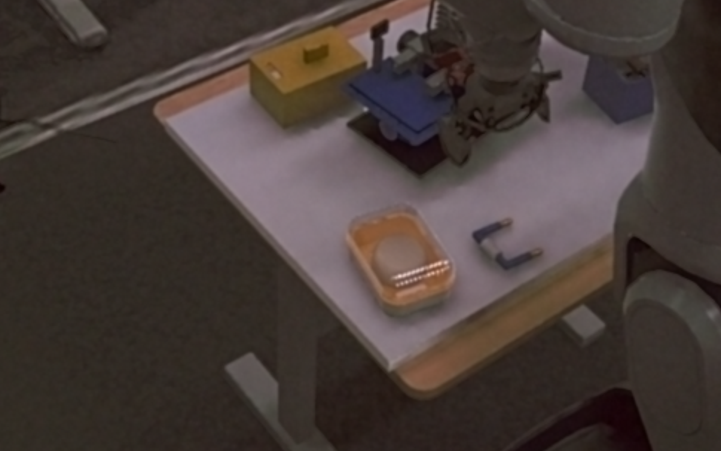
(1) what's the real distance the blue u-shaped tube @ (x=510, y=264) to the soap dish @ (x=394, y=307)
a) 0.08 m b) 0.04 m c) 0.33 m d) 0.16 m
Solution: d)
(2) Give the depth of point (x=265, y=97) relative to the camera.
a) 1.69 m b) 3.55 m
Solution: a)
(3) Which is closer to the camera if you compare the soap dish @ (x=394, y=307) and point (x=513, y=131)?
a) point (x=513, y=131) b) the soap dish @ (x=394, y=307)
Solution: b)
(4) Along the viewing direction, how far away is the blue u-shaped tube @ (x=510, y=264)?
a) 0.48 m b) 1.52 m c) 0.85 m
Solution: b)
